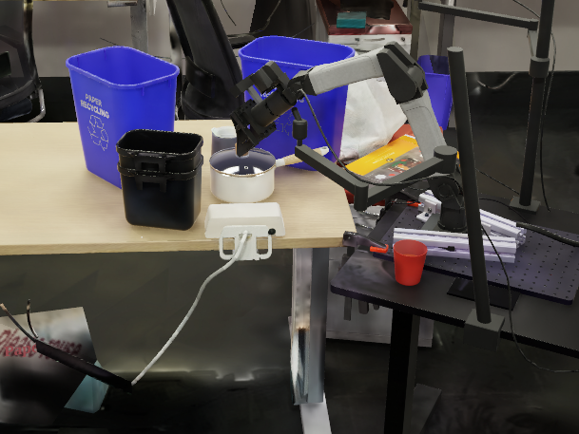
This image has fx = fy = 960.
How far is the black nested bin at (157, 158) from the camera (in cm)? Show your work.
Actual span ≈ 19.8 cm
Opposite edges: (116, 147), (201, 154)
Span in pixels = √((201 − 116)² + (154 − 147)²) = 85 px
Distance = focal length × actual span / span in pixels = 960 × 19.8 / 85 = 223.6 cm
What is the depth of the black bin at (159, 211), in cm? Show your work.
Actual span ≈ 18.6 cm
Opposite edges: (122, 197), (201, 192)
Span in pixels = √((201 − 122)² + (197 − 192)²) = 79 px
Distance = focal length × actual span / span in pixels = 960 × 18.6 / 79 = 226.0 cm
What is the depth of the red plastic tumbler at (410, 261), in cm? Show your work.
Actual span ≈ 10.3 cm
Opposite edges: (410, 239), (410, 285)
Span in pixels = 285 − 239 = 46 px
Distance = focal length × actual span / span in pixels = 960 × 10.3 / 46 = 215.0 cm
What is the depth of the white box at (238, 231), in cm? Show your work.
Actual span ≈ 18.7 cm
Opposite edges: (205, 233), (285, 230)
Span in pixels = √((285 − 205)² + (233 − 230)²) = 80 px
Distance = focal length × actual span / span in pixels = 960 × 18.7 / 80 = 224.4 cm
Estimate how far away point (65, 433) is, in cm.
268.6
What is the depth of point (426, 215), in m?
2.361
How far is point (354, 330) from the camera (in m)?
3.094
